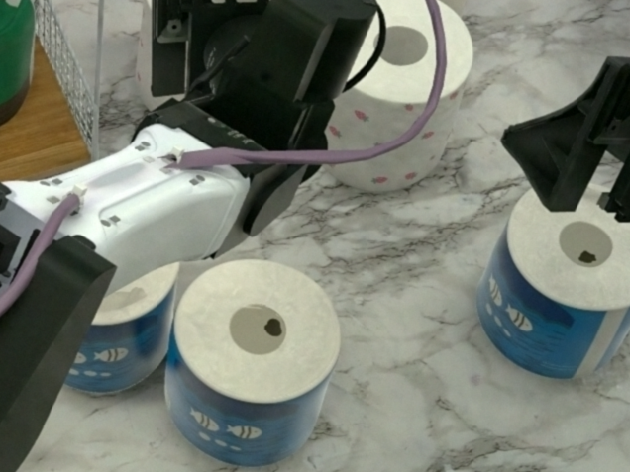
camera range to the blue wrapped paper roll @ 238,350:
1071 millimeters
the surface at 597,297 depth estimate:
1134 millimeters
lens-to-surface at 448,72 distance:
1207 millimeters
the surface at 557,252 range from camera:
1150 millimeters
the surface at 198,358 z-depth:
1064 millimeters
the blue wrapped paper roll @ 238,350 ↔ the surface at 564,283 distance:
237 millimeters
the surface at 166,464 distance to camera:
1132 millimeters
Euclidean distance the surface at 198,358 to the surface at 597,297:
284 millimeters
